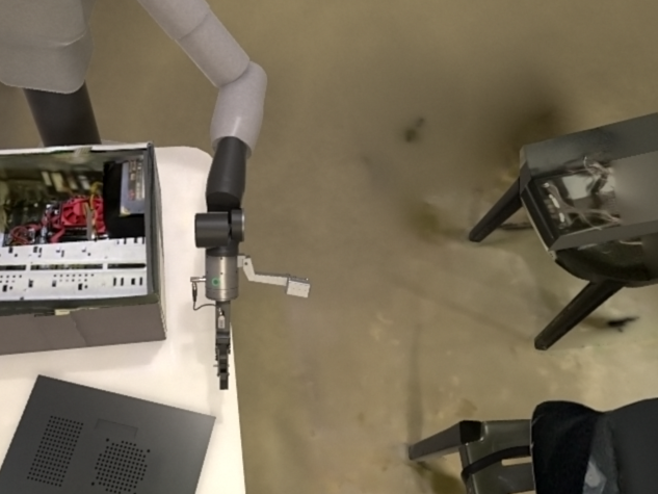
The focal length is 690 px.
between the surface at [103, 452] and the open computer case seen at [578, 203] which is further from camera The open computer case seen at [578, 203]
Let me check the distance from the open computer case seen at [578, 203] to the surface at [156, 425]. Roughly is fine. Roughly 1.3 m
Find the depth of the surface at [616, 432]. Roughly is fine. Roughly 1.5 m
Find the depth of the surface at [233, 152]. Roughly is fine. Roughly 1.2 m
